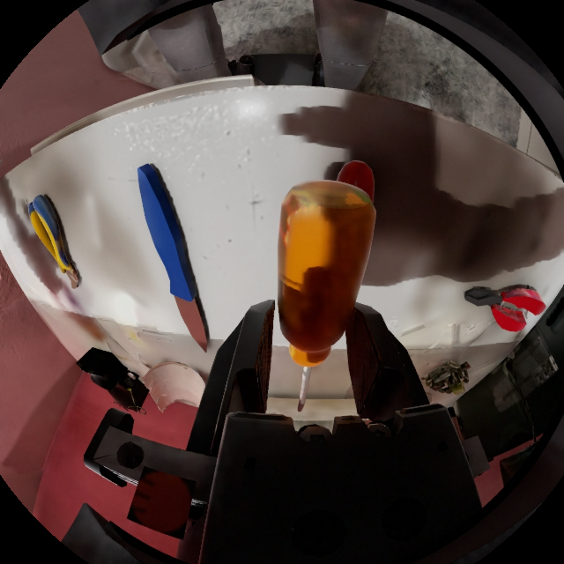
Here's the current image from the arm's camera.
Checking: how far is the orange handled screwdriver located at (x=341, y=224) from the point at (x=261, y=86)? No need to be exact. approximately 4 inches
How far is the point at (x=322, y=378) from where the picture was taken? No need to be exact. approximately 11 inches
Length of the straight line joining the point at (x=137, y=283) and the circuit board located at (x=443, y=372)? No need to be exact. approximately 15 inches
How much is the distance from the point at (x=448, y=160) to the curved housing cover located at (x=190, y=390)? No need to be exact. approximately 17 inches
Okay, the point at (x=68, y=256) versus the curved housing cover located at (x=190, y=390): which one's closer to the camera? the point at (x=68, y=256)
